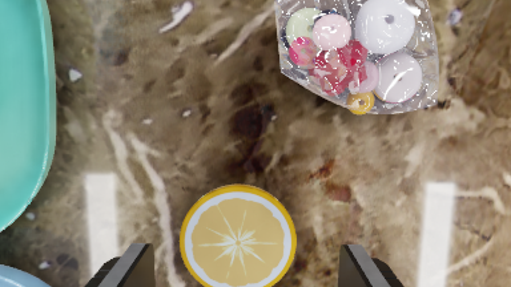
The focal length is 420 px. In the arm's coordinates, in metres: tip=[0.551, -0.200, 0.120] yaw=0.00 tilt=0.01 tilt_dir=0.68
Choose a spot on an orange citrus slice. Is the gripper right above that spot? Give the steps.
Orange citrus slice: at (234, 233)
Spot straight below the gripper: (247, 240)
Offset right in the picture ≈ -0.005 m
Offset up in the picture ≈ 0.003 m
Picture right, in the arm's axes = (cos(yaw), sin(yaw)) = (cos(0.00), sin(0.00)) = (1.000, 0.000)
Picture up, in the arm's axes = (-sin(yaw), cos(yaw)) = (0.000, 1.000)
Move = offset right × picture right + offset up × picture up = -0.005 × (1.000, 0.000) + 0.003 × (0.000, 1.000) = (-0.005, 0.003) m
New position = tip + move = (0.551, -0.200) + (-0.005, 0.003) = (0.546, -0.197) m
Length of the move = √((-0.005)² + 0.003²) = 0.006 m
Lined up (within 0.02 m)? 0.006 < 0.02, so yes
